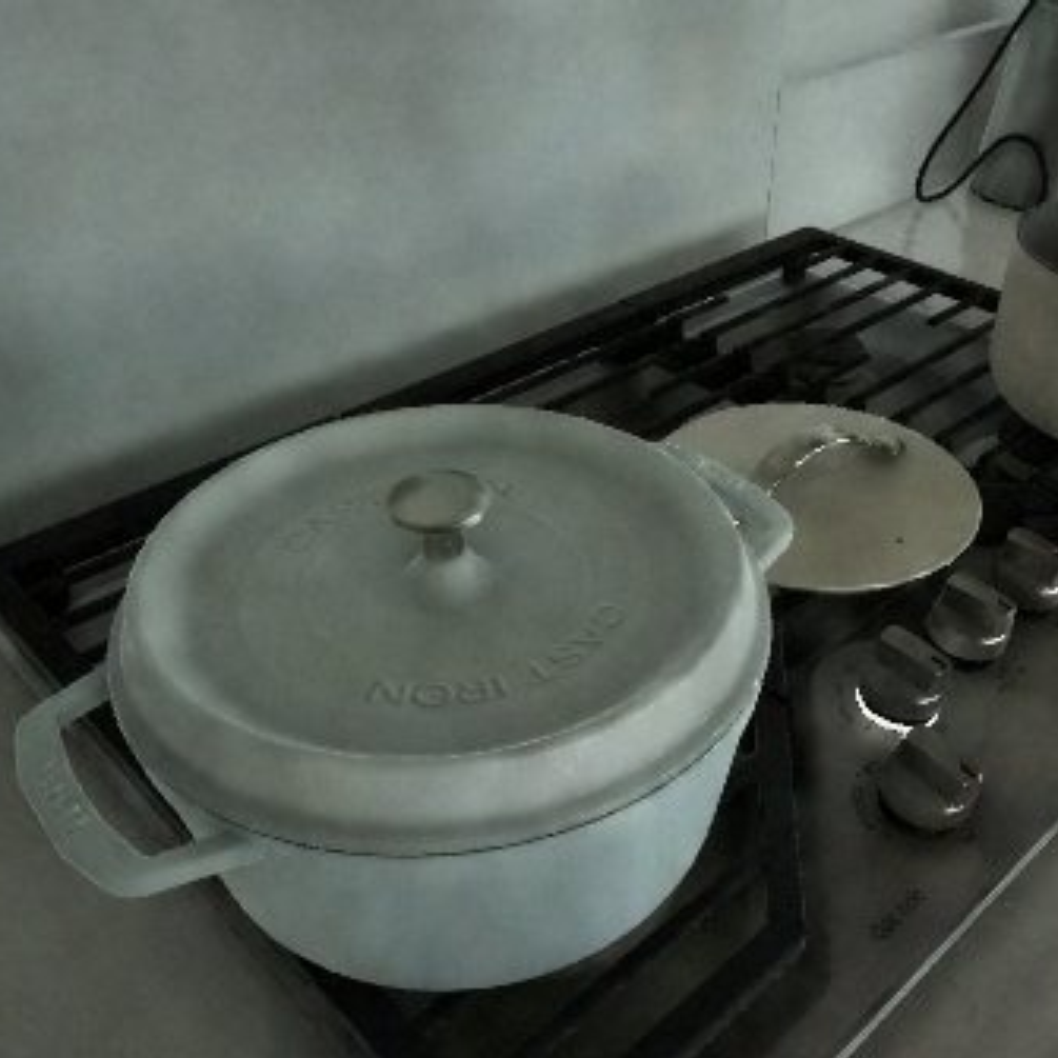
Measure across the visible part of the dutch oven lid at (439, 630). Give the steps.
Actual size ≈ 22.4 cm
Edges: (110, 630), (770, 630)
Size in the image = 770 - 110 = 660 px
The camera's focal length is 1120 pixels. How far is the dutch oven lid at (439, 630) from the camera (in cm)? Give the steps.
Distance = focal length × actual size / size in the image = 1120 × 22.4 / 660 = 38.0 cm
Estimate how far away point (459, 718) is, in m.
0.360
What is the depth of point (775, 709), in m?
0.538
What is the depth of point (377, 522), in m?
0.445
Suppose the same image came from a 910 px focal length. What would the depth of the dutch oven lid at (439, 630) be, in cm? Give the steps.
Distance = focal length × actual size / size in the image = 910 × 22.4 / 660 = 30.9 cm
